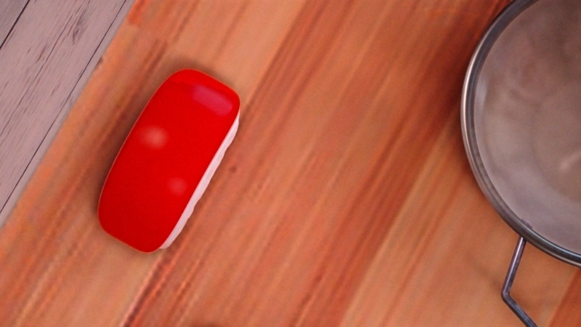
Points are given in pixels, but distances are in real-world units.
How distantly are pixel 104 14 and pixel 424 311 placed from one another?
0.137 metres

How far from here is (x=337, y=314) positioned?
0.570 m

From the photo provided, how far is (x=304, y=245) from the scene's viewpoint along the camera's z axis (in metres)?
0.574

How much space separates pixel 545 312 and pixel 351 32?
0.110 metres

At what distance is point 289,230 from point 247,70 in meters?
0.054

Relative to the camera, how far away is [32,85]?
515 millimetres

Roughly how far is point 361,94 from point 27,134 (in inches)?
4.40

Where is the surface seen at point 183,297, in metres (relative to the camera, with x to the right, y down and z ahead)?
(-0.034, 0.042, 0.569)

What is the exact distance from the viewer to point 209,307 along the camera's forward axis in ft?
1.866

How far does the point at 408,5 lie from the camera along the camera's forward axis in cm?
59.2

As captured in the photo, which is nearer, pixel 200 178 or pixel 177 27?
pixel 200 178

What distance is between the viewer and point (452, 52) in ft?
1.931

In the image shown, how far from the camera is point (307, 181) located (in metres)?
0.578

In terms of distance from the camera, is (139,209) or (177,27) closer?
(139,209)

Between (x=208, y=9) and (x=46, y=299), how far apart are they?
4.23 inches

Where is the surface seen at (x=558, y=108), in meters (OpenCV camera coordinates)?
(0.087, -0.018, 0.585)

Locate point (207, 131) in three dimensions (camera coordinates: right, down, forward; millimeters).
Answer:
(-25, -10, 551)

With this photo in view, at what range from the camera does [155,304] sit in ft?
1.865

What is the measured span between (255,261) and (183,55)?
0.072 meters

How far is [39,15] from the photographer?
1.586 ft
